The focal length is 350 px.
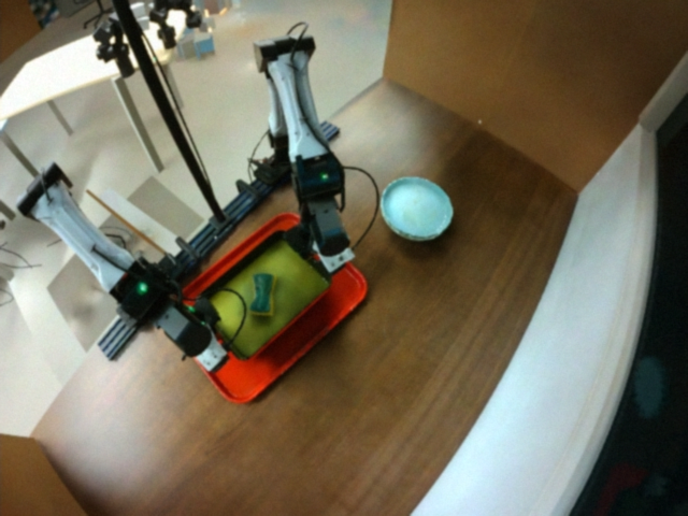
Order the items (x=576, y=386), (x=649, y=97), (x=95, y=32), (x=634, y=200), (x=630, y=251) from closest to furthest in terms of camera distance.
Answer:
(x=576, y=386) → (x=630, y=251) → (x=634, y=200) → (x=649, y=97) → (x=95, y=32)

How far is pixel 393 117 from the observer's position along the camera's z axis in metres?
1.05

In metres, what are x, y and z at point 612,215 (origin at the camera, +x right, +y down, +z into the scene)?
(0.597, -0.095, 0.605)

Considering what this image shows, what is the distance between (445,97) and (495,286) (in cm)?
67.0

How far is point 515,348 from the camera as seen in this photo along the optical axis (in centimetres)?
73.6

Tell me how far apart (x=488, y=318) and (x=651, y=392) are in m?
0.50

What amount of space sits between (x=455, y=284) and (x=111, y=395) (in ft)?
2.87

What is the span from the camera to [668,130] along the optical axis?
52.2 cm

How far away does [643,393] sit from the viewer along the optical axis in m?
0.28

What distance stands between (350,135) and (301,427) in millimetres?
806

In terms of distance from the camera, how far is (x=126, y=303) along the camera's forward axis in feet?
1.42

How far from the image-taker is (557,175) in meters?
0.98

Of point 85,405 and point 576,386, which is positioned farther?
point 85,405

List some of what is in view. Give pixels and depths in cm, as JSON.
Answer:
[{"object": "light blue plate", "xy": [402, 197], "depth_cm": 88.5}]

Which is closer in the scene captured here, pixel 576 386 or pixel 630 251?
pixel 576 386

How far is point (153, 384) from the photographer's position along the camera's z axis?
2.191 feet

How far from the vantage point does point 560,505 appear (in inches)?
10.99

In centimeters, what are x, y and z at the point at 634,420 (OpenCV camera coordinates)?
(34.1, 19.1, 27.1)
